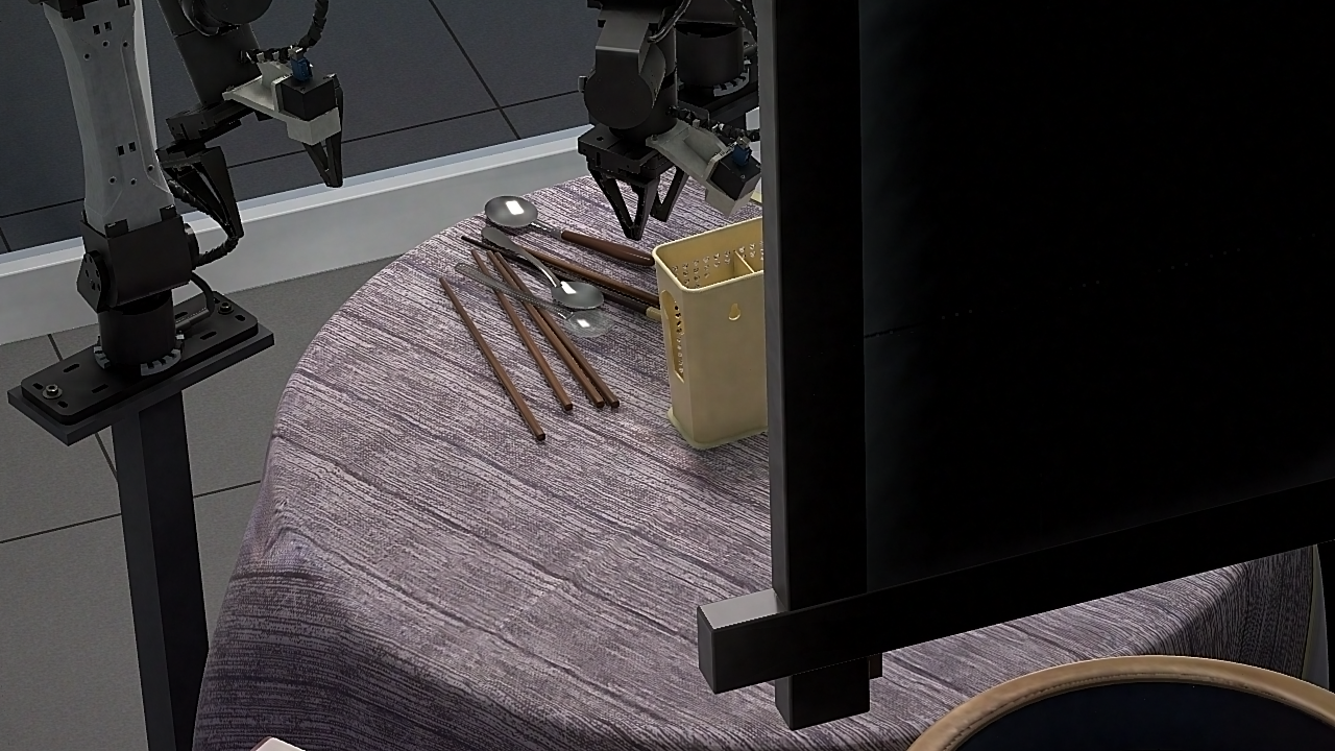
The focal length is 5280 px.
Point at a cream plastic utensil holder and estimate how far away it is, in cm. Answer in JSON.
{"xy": [726, 353], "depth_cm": 417.9}
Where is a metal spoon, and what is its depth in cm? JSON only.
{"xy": [522, 213], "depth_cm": 451.2}
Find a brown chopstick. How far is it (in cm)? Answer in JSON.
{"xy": [606, 393], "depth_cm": 427.9}
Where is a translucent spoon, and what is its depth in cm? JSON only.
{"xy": [580, 320], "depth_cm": 437.3}
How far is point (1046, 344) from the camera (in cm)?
298.7
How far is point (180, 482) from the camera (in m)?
4.406
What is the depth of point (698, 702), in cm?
395.9
